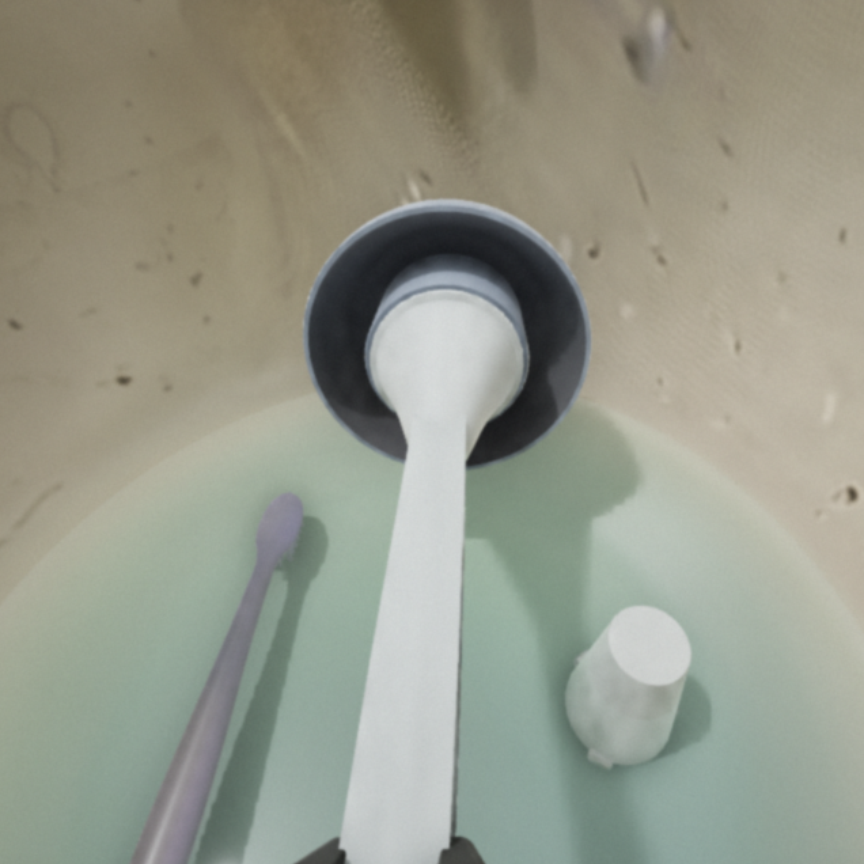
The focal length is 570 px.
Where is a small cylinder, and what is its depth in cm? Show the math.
Location: (652, 639)
Opposite edges: (622, 714), (657, 608)
Size in pixels = sqrt((657 - 622)**2 + (714 - 608)**2) = 112 px
Physical size ~ 3.3 cm
Depth = focal length * physical size / size in pixels = 570 * 3.3 / 112 = 16.8 cm
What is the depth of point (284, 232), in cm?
25.7
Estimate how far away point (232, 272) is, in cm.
25.4
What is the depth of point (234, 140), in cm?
23.7
